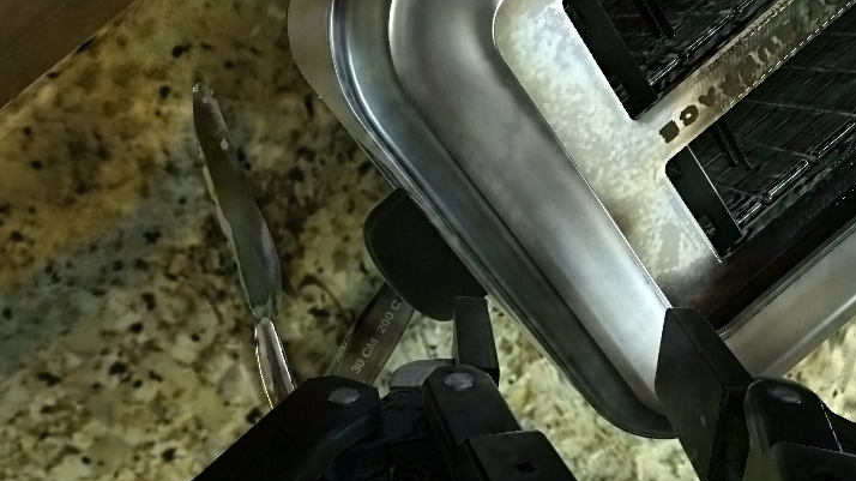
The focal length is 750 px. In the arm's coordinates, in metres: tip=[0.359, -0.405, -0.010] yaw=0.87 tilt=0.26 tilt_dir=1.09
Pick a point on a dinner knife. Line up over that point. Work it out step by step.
Dinner knife: at (219, 161)
Going straight down, the gripper lands at: (519, 291)
Gap right in the image ≈ -0.083 m
Gap up in the image ≈ 0.005 m
Image right, in the arm's axes = (cos(yaw), sin(yaw)) = (cos(0.87), sin(0.87)) = (0.645, 0.764)
Image up, in the arm's axes = (-sin(yaw), cos(yaw)) = (-0.764, 0.645)
Move = gap right × image right + gap up × image up = -0.083 × (0.645, 0.764) + 0.005 × (-0.764, 0.645) = (-0.057, -0.060) m
New position = tip + move = (0.359, -0.405) + (-0.057, -0.060) = (0.302, -0.465) m
Length of the move = √((-0.057)² + (-0.060)²) = 0.083 m
Lined up to begin with (within 0.02 m)? 0.083 ≥ 0.02, so no
